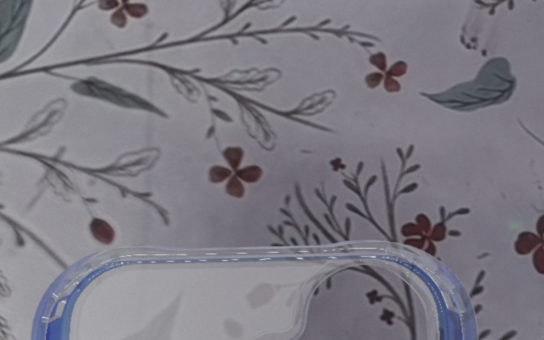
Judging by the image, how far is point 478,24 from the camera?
148mm

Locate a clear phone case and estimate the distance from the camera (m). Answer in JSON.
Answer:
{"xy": [136, 298], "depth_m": 0.092}

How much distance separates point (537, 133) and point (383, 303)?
2.70 inches

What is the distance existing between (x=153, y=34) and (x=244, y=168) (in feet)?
0.164

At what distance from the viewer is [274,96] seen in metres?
0.145

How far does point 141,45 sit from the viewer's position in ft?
0.475

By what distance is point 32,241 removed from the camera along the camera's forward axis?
139 mm

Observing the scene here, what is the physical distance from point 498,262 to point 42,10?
15.6 centimetres

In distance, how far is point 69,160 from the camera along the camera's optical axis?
141 mm

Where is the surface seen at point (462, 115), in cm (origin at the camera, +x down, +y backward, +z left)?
(-1.7, -14.6, -5.8)

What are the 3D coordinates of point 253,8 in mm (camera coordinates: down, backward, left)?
(-50, -147, 6)

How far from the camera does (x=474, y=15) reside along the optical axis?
0.149m

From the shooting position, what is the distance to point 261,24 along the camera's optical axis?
5.77 inches

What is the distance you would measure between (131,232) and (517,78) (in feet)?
0.410

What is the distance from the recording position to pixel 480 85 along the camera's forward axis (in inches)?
5.78
